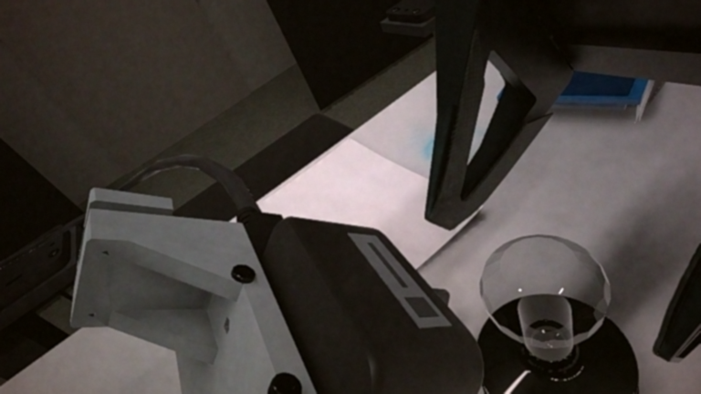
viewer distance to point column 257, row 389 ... 0.06m
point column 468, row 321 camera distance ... 0.19m
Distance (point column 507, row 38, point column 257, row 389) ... 0.12m
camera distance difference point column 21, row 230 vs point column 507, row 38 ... 1.42m
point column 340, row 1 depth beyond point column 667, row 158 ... 1.64m
